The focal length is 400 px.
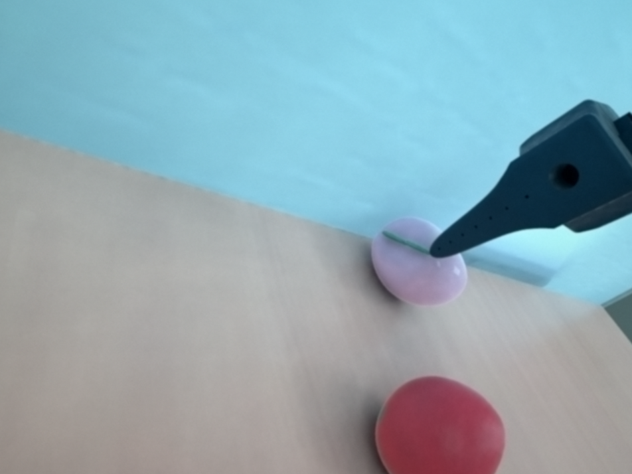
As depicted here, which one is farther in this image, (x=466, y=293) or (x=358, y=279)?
(x=466, y=293)

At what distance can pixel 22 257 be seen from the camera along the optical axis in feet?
0.448

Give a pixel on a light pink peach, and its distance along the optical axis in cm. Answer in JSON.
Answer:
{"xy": [404, 274], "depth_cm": 24.9}

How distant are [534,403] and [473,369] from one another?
0.073 m

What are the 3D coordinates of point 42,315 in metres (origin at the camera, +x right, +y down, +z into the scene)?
(-0.088, 0.025, 0.129)

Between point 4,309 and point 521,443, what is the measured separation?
29.2 cm

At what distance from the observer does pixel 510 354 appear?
342mm

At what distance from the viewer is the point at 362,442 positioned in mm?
180

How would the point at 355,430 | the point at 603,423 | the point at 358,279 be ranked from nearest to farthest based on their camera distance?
the point at 355,430, the point at 358,279, the point at 603,423

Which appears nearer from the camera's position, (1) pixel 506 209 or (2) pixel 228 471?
(2) pixel 228 471

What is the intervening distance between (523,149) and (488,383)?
0.186 meters

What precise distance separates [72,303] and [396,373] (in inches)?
6.52

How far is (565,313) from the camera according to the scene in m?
0.538

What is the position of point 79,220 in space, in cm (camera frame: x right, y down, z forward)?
(-9.4, -0.7, 15.9)

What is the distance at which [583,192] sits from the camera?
14.5 cm

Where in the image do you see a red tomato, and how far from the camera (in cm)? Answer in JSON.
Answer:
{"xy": [433, 426], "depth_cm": 15.8}

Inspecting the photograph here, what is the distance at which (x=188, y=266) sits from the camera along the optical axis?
0.180 metres

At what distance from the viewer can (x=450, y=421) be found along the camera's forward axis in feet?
0.520

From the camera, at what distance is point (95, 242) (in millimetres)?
158
